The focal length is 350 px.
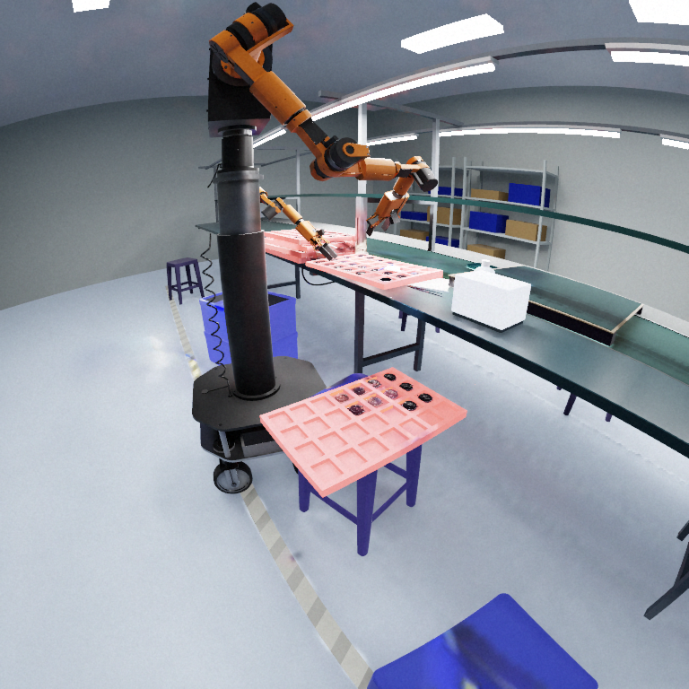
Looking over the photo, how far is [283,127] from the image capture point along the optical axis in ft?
5.983

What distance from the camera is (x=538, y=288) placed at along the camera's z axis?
3.532 ft

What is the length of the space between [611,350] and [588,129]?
1.116 meters

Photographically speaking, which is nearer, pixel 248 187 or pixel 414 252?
pixel 248 187

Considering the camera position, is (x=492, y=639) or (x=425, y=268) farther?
(x=425, y=268)

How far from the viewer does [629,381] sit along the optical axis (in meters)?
0.579

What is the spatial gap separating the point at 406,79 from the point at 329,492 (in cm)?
127.8

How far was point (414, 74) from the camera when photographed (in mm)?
909

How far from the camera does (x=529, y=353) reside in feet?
2.335

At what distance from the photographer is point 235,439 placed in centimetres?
121.9

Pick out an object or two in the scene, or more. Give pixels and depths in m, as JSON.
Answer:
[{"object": "post", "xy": [361, 248], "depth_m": 1.652}, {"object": "white box", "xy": [504, 312], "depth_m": 0.787}, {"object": "red tray", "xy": [329, 443], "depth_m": 0.847}, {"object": "blue stool", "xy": [366, 510], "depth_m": 0.943}, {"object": "wood framed green board", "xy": [579, 299], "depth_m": 0.985}]

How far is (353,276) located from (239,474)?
0.868 metres

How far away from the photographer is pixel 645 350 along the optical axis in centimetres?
72.9

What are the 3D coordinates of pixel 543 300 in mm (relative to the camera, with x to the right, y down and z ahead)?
(617, -138, 948)

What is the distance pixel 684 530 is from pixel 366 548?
4.536ft

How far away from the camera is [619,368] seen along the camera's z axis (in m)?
0.635

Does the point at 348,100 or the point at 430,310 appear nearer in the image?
the point at 430,310

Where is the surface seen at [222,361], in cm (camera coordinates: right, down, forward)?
(-81.0, 11.1, 221.0)
